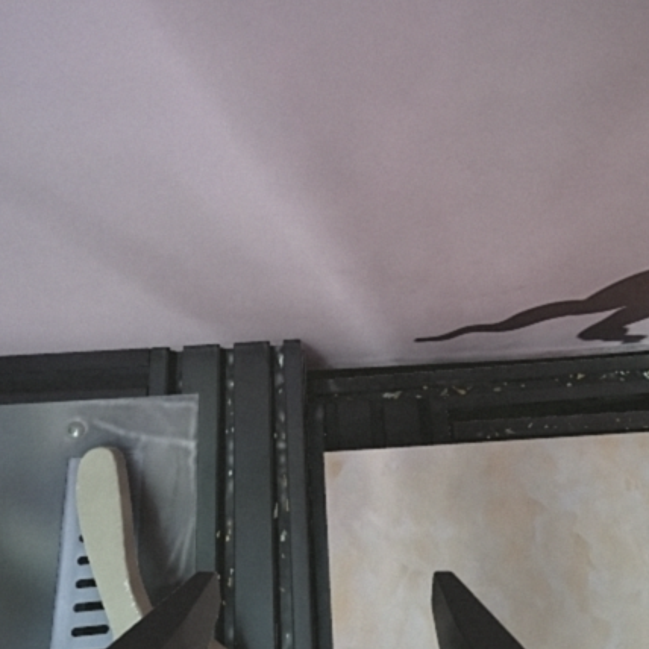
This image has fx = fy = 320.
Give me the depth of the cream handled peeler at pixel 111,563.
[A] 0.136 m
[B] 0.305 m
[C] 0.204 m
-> [A] 0.136 m
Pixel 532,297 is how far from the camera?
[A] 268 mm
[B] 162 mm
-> [B] 162 mm
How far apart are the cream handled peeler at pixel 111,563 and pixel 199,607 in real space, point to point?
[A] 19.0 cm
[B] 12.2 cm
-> [B] 12.2 cm
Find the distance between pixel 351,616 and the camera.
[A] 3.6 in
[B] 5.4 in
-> [B] 5.4 in
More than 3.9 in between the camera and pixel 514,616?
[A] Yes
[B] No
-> [A] Yes
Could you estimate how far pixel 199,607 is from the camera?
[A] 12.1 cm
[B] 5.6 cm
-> [B] 5.6 cm
